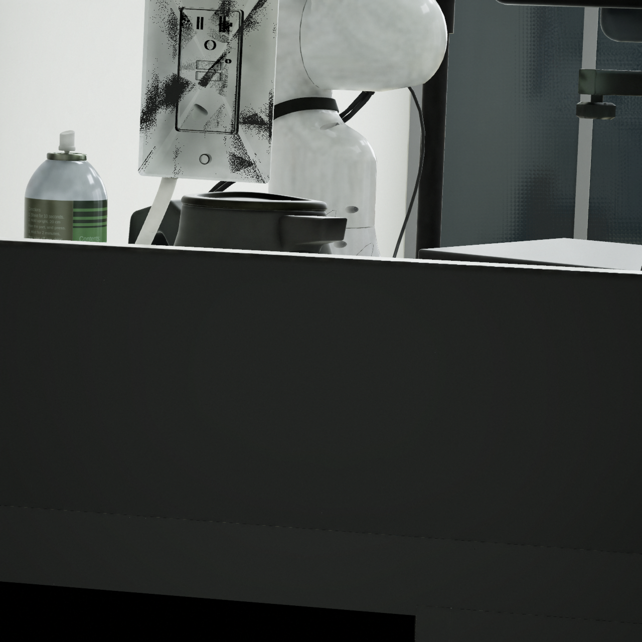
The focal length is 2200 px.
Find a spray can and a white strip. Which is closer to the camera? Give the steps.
Spray can: pixel (54, 190), depth ≈ 171.8 cm
White strip: pixel (162, 194), depth ≈ 123.6 cm
Depths: 123.6 < 171.8
Closer: white strip
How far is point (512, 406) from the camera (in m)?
1.190
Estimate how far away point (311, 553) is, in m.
1.220
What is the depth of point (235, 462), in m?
1.223
